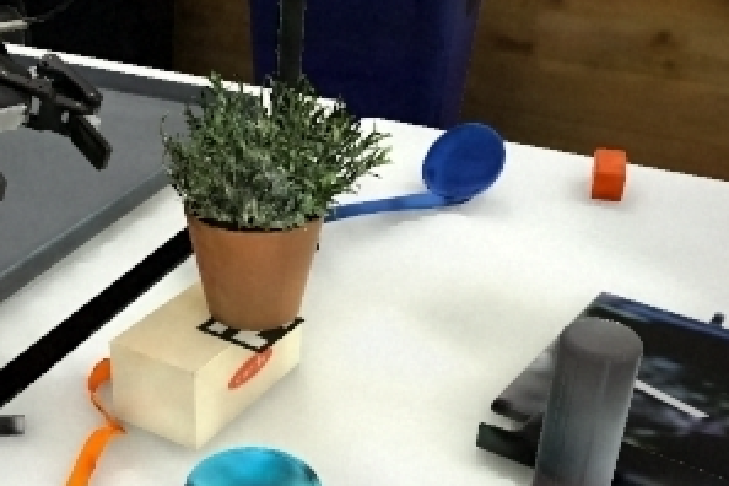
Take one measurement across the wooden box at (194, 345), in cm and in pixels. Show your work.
Actual span: about 9.1 cm
Edges: (161, 307), (247, 407)
Apparent span = sqrt((247 - 161)^2 + (407 - 307)^2) = 132 px
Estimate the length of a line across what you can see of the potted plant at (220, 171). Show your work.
Actual span: about 11.8 cm
Edges: (159, 133), (318, 234)
Apparent span = sqrt((318 - 159)^2 + (234 - 133)^2) = 188 px
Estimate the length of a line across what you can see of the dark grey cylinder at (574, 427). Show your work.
Actual span: about 4.3 cm
Edges: (542, 420), (620, 438)
Apparent span = sqrt((620 - 542)^2 + (438 - 420)^2) = 80 px
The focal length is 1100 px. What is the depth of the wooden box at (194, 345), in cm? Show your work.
Distance from the camera = focal length * actual span / apparent span = 1100 * 9.1 / 132 = 75.8 cm
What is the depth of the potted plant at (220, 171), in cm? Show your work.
Distance from the camera = focal length * actual span / apparent span = 1100 * 11.8 / 188 = 69.0 cm
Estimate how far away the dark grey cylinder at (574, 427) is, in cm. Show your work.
Distance from the camera = focal length * actual span / apparent span = 1100 * 4.3 / 80 = 59.1 cm
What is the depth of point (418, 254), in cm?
96.4
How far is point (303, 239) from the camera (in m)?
0.693
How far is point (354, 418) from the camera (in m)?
0.757
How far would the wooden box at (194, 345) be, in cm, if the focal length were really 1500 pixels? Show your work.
Distance from the camera = focal length * actual span / apparent span = 1500 * 9.1 / 132 = 103.4 cm
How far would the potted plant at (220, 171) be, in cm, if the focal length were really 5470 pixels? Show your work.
Distance from the camera = focal length * actual span / apparent span = 5470 * 11.8 / 188 = 343.3 cm
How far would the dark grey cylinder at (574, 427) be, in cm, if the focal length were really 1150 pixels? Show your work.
Distance from the camera = focal length * actual span / apparent span = 1150 * 4.3 / 80 = 61.8 cm
